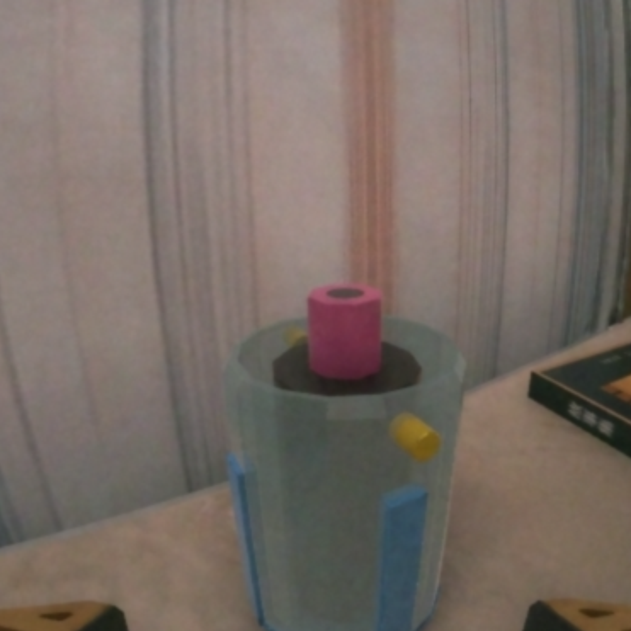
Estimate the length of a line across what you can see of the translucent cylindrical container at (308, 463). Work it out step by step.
Real span ≈ 4.8 cm
Edges: (231, 492), (452, 487)
Apparent span = √((452 − 231)² + (492 − 487)²) = 221 px
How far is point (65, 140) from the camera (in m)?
0.186
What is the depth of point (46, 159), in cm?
18.4
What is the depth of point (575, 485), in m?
0.174
